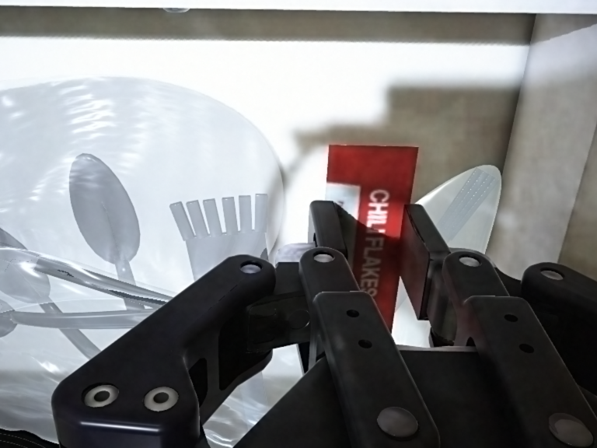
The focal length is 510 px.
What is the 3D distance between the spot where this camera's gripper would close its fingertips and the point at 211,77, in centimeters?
8.2

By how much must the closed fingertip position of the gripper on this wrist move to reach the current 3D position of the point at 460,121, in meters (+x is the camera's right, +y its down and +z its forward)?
(0.042, -0.042, 0.030)

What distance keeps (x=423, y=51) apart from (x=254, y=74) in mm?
64

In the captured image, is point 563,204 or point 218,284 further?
point 563,204

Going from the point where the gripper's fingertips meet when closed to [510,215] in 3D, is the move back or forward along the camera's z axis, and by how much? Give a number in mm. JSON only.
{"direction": "forward", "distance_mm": 32}

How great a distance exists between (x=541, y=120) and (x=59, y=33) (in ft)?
0.58

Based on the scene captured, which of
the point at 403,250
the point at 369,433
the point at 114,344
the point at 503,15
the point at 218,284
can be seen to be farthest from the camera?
the point at 503,15

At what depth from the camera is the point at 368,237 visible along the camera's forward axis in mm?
170

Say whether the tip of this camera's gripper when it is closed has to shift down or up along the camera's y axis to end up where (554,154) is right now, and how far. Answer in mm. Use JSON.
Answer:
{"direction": "up", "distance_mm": 25}

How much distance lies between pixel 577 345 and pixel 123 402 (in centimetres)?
10.6

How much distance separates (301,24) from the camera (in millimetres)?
188

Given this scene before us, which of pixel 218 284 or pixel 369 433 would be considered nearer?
pixel 369 433

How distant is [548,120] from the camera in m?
0.18

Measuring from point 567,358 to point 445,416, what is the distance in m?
0.06

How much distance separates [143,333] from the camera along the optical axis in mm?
97

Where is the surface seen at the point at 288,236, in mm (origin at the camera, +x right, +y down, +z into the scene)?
(-4, 5, 225)

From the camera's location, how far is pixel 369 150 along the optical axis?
6.31 inches

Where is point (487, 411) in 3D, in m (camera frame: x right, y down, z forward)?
(0.031, 0.031, 0.086)

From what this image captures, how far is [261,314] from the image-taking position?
120mm

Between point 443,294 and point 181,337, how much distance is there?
0.07 meters

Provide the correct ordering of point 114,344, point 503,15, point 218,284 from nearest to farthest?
point 114,344, point 218,284, point 503,15

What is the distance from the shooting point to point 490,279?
0.12 meters

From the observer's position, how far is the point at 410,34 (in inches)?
7.51

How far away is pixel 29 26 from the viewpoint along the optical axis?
0.608 ft

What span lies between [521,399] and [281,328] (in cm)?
5.7

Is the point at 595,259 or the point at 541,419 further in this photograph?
the point at 595,259

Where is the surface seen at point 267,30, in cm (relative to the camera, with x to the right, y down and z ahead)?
(-1.2, -7.1, 18.9)
